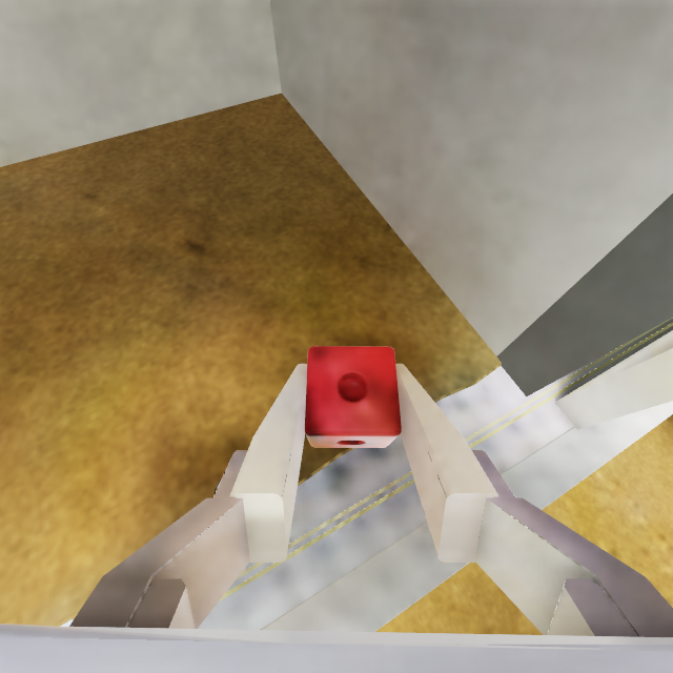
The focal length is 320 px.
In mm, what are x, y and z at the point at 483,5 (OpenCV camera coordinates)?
(47, -107, 103)

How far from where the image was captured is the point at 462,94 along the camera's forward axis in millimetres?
123

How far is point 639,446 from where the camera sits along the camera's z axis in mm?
375

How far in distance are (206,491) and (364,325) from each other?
11.0 centimetres

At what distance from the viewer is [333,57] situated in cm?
19.1

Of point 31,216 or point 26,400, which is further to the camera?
point 31,216

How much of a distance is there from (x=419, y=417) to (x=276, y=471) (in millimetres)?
43

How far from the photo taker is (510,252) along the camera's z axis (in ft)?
0.44

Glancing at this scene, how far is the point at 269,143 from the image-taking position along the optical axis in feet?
0.83

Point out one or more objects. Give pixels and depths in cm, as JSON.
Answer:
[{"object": "red block", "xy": [364, 409], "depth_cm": 11.3}, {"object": "sliding cabinet door", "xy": [596, 400], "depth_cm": 13.7}]

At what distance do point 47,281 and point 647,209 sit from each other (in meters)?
0.28

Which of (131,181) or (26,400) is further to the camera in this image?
(131,181)

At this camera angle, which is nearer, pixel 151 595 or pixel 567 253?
pixel 151 595

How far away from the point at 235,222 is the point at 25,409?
0.15 meters

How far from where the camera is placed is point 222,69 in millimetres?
255

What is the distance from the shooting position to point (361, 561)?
0.13 m

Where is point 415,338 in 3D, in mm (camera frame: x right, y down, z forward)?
(43, 1, 175)

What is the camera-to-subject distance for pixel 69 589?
0.406ft
